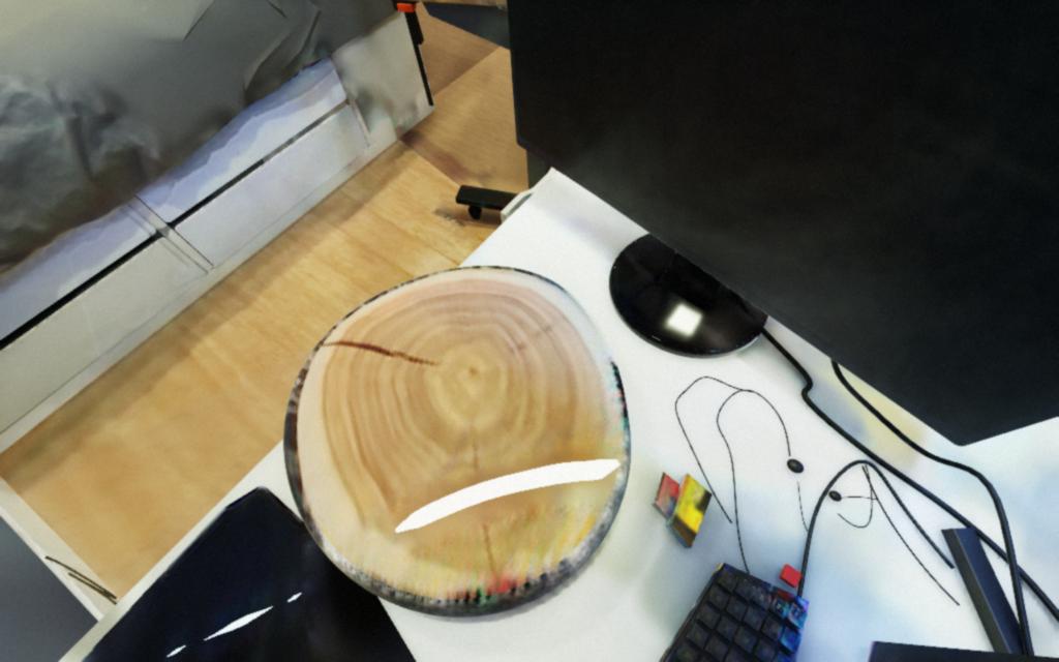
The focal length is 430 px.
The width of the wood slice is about 337 millimeters.
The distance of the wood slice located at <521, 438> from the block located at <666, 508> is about 161 millimeters.
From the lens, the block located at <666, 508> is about 430 millimeters away.
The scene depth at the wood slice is 421 millimeters.
